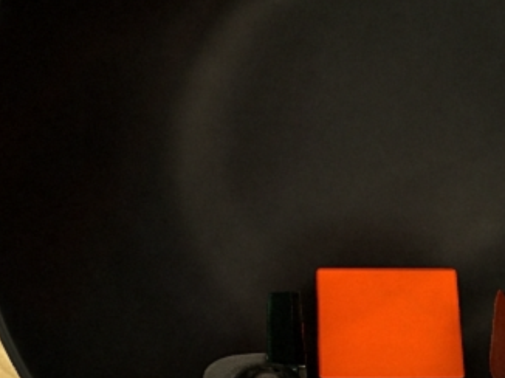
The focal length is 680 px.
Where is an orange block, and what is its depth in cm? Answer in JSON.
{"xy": [350, 313], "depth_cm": 17.1}
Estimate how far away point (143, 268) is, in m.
0.168
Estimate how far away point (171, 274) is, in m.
0.174
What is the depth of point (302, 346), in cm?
12.8
